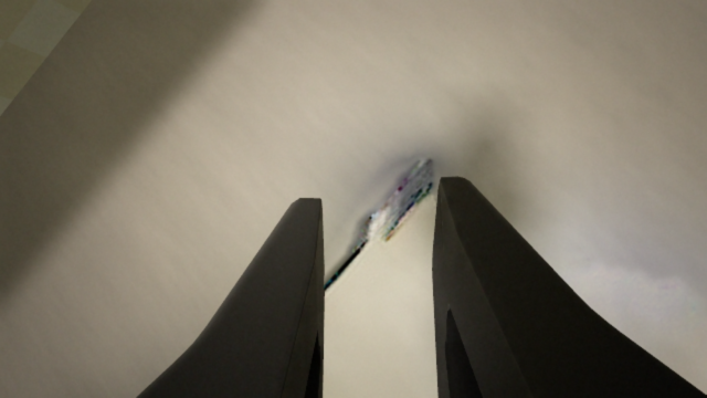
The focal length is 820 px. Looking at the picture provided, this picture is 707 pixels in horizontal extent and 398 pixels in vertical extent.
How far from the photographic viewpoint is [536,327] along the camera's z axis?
0.188ft

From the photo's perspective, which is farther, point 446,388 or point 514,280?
point 446,388

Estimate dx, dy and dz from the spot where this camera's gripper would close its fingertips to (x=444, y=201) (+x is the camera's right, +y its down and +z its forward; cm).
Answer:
(0.6, -0.3, -1.1)

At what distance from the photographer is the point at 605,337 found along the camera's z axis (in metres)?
0.056

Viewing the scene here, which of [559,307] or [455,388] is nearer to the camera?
[559,307]

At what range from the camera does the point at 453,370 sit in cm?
8.4

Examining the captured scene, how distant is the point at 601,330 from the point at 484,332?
1.0 centimetres

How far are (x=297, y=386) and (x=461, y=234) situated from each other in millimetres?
20

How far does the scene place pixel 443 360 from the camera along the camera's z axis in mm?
86

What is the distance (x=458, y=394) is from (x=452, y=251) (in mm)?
15

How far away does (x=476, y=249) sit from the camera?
7.0cm

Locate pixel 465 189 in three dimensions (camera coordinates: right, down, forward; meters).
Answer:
(0.012, -0.001, 0.085)

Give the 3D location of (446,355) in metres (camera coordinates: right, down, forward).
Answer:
(0.010, 0.016, 0.085)

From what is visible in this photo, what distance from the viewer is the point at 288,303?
0.220 feet

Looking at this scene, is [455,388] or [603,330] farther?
[455,388]

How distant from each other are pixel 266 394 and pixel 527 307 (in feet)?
0.065

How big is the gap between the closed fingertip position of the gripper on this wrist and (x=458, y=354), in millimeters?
19

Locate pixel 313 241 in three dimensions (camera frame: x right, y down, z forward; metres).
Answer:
(-0.004, 0.004, 0.080)

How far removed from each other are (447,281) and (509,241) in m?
0.012

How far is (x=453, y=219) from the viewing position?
78mm

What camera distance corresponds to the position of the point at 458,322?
76mm

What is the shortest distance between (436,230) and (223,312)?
3.4 cm

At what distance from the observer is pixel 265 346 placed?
2.38 inches
